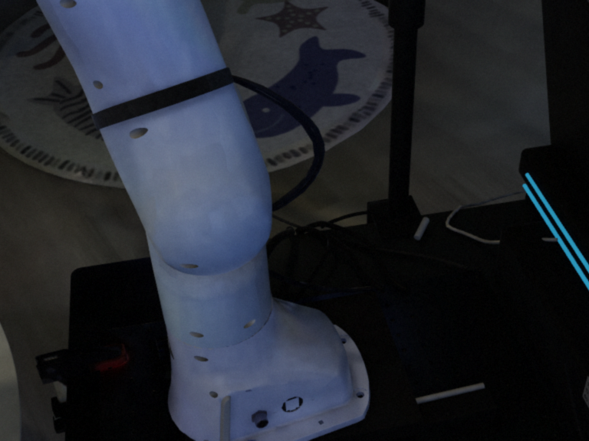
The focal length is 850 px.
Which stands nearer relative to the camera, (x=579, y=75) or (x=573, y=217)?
(x=579, y=75)

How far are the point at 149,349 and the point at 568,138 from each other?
0.580 metres

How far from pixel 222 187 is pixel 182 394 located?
338 mm

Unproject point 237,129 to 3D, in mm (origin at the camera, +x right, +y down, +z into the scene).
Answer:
(-44, -69, 648)

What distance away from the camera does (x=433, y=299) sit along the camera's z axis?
1094 mm

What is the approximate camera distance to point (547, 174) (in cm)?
107.6

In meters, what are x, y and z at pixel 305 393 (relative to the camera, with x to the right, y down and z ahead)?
(0.012, 0.180, 0.881)

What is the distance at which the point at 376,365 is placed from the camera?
3.167 ft

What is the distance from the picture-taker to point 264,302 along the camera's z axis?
81.8 cm

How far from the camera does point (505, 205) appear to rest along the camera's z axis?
124.9cm

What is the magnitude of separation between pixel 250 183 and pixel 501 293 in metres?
0.569

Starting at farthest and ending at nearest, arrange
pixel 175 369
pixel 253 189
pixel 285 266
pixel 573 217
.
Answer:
pixel 285 266 > pixel 573 217 > pixel 175 369 > pixel 253 189

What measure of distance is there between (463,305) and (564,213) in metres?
0.172

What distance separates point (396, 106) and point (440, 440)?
423mm

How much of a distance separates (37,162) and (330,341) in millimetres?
1912

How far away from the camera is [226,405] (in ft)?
2.760

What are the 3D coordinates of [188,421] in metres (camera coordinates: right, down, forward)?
(-0.112, 0.213, 0.896)

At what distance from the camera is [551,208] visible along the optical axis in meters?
1.051

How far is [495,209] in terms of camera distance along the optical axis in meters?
1.243

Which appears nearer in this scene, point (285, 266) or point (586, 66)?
point (586, 66)

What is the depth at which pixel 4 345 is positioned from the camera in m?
1.069

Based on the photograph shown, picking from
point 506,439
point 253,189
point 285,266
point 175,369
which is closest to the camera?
point 253,189
